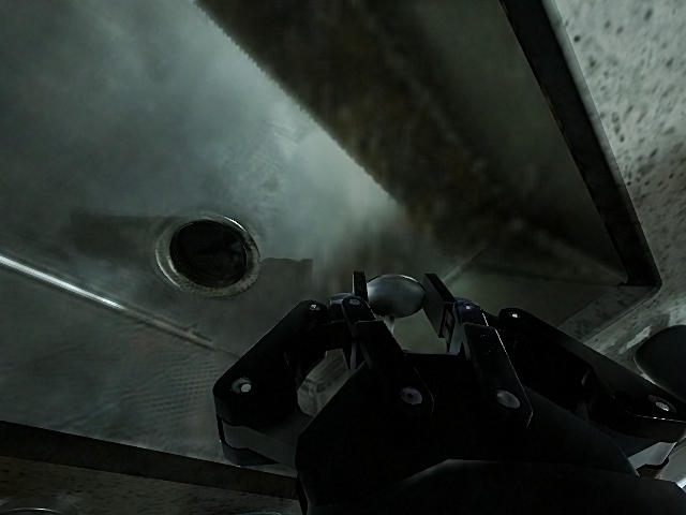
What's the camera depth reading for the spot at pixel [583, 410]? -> It's 8.5 centimetres away.
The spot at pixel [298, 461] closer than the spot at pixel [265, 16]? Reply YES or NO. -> YES.
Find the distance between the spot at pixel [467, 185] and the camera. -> Roughly 30.5 centimetres from the viewpoint.
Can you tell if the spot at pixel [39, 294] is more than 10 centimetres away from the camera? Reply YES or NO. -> YES.
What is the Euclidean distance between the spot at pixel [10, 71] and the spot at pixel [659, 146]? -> I get 42.4 centimetres.
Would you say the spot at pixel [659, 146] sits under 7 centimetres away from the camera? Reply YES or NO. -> NO.
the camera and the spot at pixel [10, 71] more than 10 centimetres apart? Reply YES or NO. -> YES.
